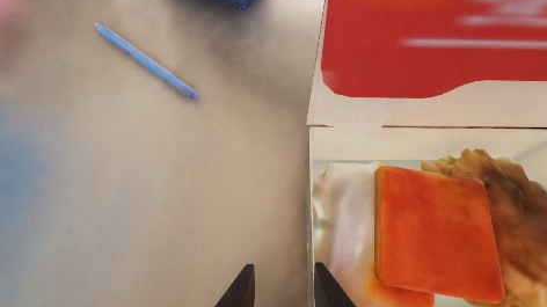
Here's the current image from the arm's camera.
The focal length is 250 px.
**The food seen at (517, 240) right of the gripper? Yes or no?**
Yes.

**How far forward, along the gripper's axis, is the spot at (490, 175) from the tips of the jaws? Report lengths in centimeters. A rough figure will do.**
6 cm in the pointing direction.

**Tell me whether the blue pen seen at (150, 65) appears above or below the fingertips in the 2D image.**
The blue pen seen at (150, 65) appears above the fingertips in the 2D image.

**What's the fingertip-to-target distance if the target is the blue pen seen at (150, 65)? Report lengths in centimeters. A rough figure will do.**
22 cm.

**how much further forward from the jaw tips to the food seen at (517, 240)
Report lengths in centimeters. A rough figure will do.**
3 cm from the fingertips.

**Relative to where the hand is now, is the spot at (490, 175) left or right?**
Right, I think.

